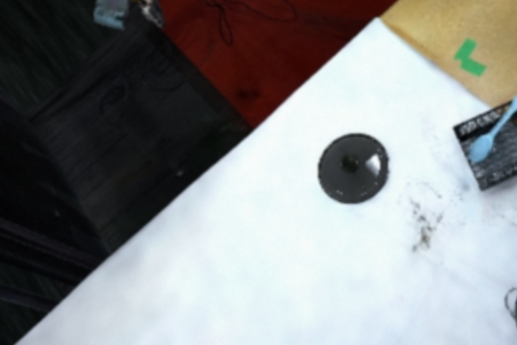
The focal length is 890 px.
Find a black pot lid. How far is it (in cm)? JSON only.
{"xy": [353, 155], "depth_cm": 145.6}
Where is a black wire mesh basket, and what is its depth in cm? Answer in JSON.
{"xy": [482, 183], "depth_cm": 139.2}
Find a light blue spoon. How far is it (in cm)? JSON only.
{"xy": [485, 147], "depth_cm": 143.1}
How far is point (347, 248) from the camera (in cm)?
144.2
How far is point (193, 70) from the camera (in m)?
2.466
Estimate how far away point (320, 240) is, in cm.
145.6
